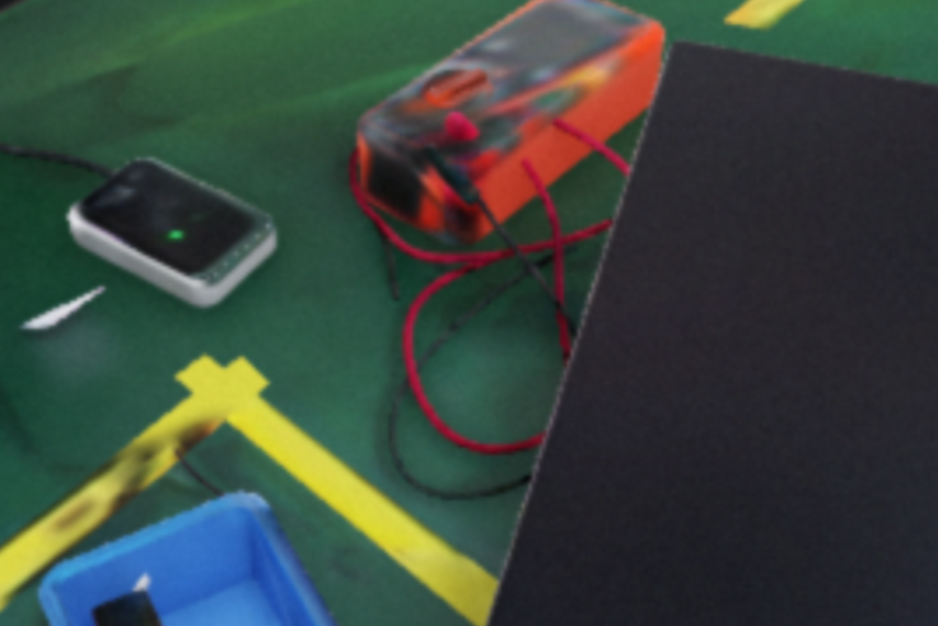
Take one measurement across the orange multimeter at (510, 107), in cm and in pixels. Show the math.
Physical size ~ 9.2 cm
Edge pixels: (468, 45), (558, 178)
Size in the image = sqrt((558 - 468)**2 + (178 - 45)**2) = 161 px
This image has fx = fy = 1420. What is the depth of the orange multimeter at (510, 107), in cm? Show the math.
Distance from the camera = focal length * physical size / size in the image = 1420 * 9.2 / 161 = 81.1 cm
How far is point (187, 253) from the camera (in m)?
0.744
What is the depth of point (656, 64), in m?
0.830
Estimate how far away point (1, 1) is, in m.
1.353
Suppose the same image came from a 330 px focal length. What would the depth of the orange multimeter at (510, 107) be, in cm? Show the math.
Distance from the camera = focal length * physical size / size in the image = 330 * 9.2 / 161 = 18.9 cm
